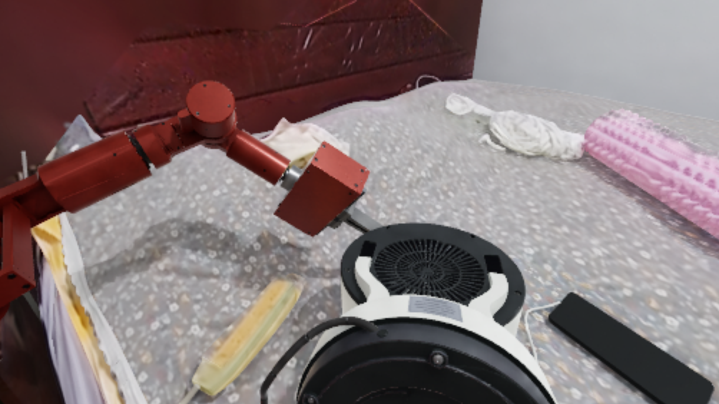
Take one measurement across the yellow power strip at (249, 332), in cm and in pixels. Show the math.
Physical span ≈ 19.2 cm
Edges: (199, 386), (302, 277)
Span in pixels = √((302 − 199)² + (386 − 277)²) = 150 px
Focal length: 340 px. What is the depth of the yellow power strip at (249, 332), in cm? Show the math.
Depth = focal length × physical span ÷ span in pixels = 340 × 19.2 ÷ 150 = 43.5 cm
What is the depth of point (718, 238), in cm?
60.0
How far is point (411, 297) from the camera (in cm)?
26.8
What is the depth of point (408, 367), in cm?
22.5
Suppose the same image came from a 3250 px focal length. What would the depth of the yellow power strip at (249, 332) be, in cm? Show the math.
Depth = focal length × physical span ÷ span in pixels = 3250 × 19.2 ÷ 150 = 416.0 cm
